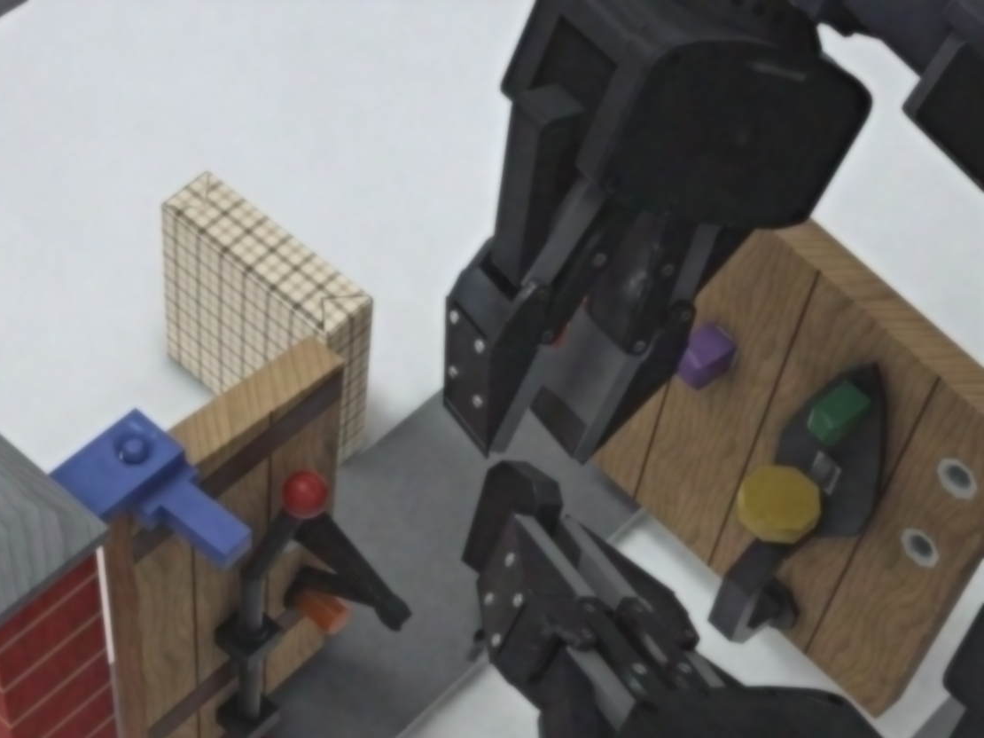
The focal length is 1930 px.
### depth from camera for the black angular latch
In centimetres, please. Return JSON.
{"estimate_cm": 68.3}

### What's the actual width across the green handled peg? In centimetres, please. Return JSON.
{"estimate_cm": 2.2}

